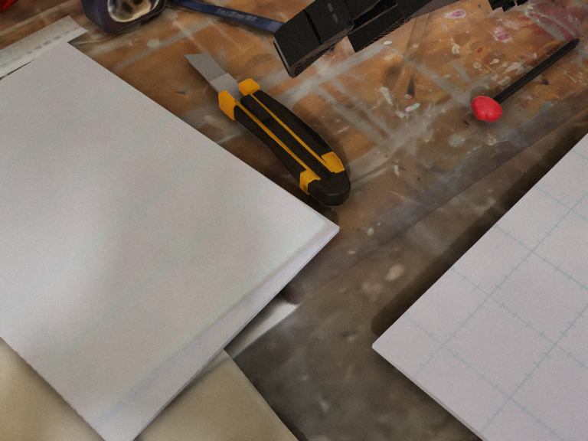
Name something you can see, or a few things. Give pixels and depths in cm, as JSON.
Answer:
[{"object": "black rod", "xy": [488, 114], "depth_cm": 59.3}, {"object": "white sheet", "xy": [119, 184], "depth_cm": 54.4}]

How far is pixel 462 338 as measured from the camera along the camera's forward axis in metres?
0.47

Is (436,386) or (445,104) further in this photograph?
(445,104)

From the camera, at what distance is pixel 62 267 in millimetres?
501

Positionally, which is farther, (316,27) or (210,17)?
(210,17)

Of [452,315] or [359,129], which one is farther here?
[359,129]

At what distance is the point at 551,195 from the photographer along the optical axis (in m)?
0.54

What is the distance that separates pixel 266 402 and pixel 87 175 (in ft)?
0.71

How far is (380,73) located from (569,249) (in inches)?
8.69

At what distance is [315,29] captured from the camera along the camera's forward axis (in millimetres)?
466

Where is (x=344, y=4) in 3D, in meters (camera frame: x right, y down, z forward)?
(0.030, -0.128, 0.448)

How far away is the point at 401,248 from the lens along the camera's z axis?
53.1 centimetres

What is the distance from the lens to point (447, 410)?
0.45 metres

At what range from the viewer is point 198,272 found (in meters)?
0.50

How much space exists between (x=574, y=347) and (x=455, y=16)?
0.34 meters

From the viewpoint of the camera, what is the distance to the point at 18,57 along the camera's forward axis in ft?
2.06

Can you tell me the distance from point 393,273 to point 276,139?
0.442 feet

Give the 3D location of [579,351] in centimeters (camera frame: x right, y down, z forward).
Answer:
(17.7, 8.1, 46.8)
